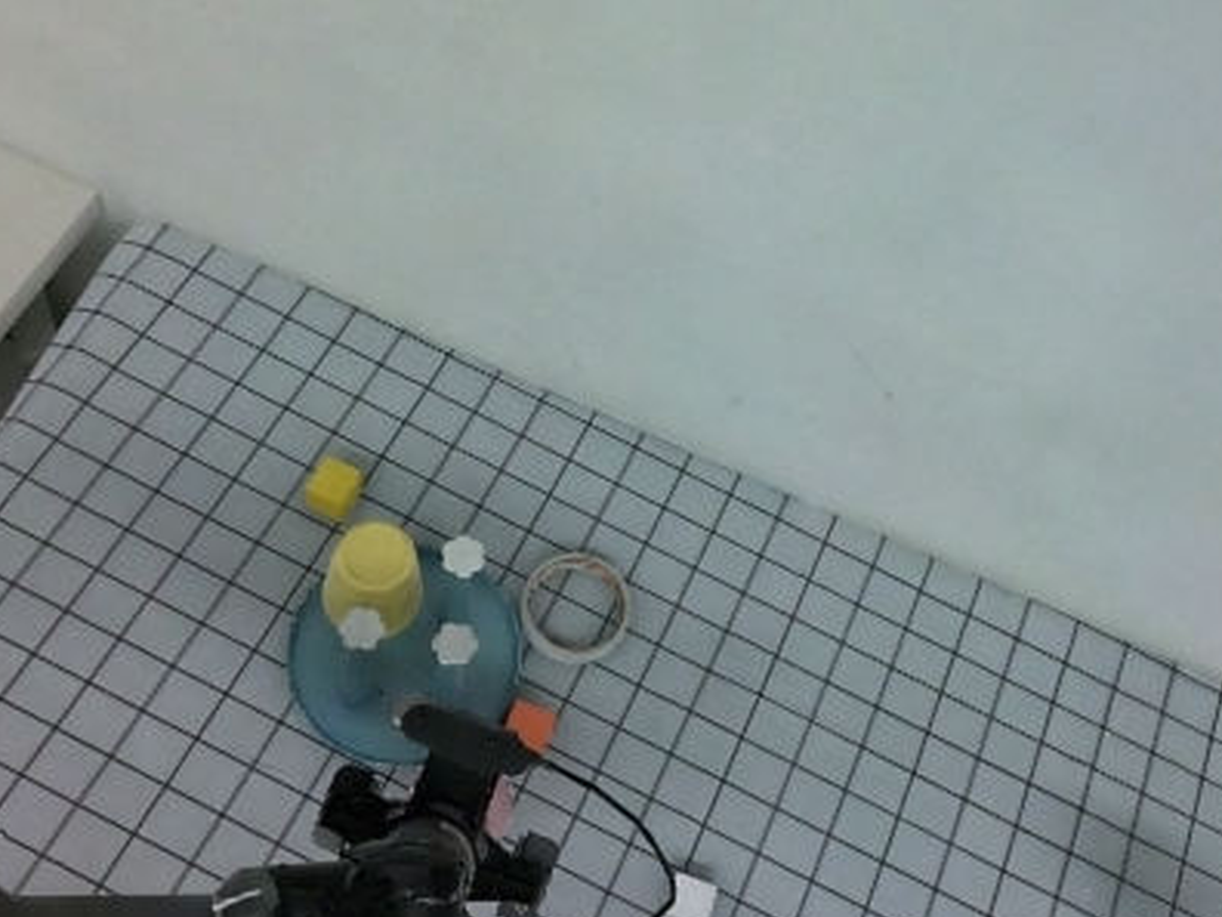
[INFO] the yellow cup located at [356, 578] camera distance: 1056 mm
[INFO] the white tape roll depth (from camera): 1231 mm
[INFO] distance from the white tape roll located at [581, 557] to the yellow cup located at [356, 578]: 230 mm
